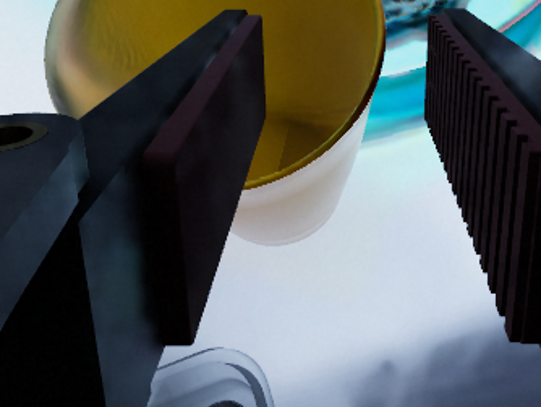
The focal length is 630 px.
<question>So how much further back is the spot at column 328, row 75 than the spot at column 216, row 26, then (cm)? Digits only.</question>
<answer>9.5</answer>
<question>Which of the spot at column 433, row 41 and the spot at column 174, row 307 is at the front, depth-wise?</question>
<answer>spot at column 174, row 307</answer>
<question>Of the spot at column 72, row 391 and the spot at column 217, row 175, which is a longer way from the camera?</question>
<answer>spot at column 217, row 175</answer>
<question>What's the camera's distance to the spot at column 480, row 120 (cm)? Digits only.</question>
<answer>7.5</answer>
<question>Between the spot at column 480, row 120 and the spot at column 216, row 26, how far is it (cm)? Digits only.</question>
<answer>5.0</answer>
